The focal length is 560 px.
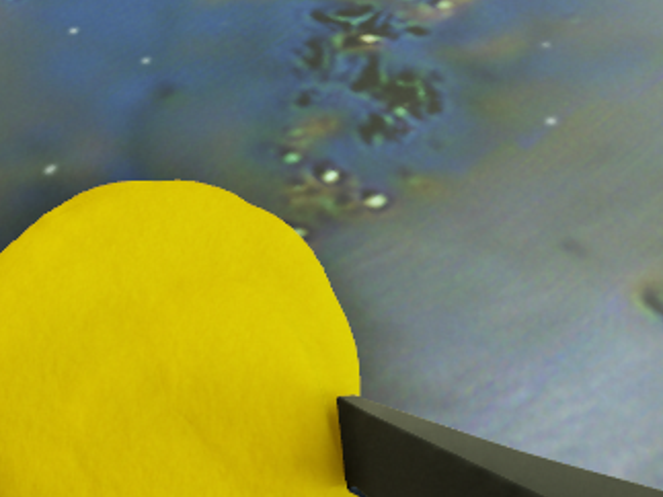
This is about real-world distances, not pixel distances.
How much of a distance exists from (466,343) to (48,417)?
0.078 m

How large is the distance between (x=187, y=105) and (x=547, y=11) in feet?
0.286

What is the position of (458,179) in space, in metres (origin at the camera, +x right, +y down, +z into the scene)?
(0.022, -0.012, 0.133)

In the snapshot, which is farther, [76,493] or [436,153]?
[436,153]

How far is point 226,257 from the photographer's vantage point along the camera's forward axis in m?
0.083

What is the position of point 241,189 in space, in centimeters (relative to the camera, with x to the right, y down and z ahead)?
(-2.0, -1.1, 12.0)

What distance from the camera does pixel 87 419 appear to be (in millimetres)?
65

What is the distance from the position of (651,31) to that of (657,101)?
2.0cm

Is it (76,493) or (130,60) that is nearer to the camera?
(76,493)

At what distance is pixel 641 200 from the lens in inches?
5.56

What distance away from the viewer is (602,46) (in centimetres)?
16.1

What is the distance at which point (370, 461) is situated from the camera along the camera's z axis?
64 millimetres

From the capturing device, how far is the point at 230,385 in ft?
0.229

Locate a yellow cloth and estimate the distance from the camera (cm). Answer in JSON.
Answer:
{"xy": [167, 450], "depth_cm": 6.4}

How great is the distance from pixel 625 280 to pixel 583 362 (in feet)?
0.066

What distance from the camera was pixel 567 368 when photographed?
0.118 meters

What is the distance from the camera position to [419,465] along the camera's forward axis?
0.180 feet
